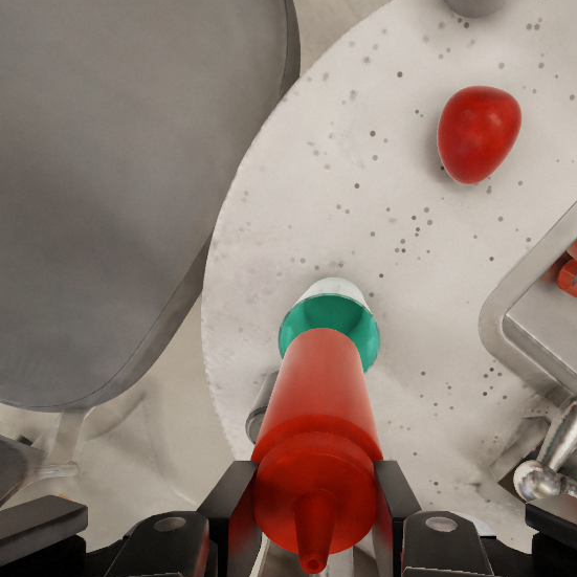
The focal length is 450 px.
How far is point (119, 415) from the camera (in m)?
0.941
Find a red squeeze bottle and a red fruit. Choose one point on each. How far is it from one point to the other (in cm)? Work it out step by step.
Red squeeze bottle: at (325, 370), depth ≈ 13.9 cm
Red fruit: at (491, 113), depth ≈ 20.1 cm
Offset across the image ≈ 13.3 cm
Depth offset = 20.1 - 13.9 = 6.2 cm
Total distance = √(offset across the image² + depth offset²) = √(13.3² + 6.2²) = 14.7 cm
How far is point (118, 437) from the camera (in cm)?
95.7
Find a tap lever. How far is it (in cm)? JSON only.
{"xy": [575, 412], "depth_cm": 25.4}
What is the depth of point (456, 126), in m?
0.209
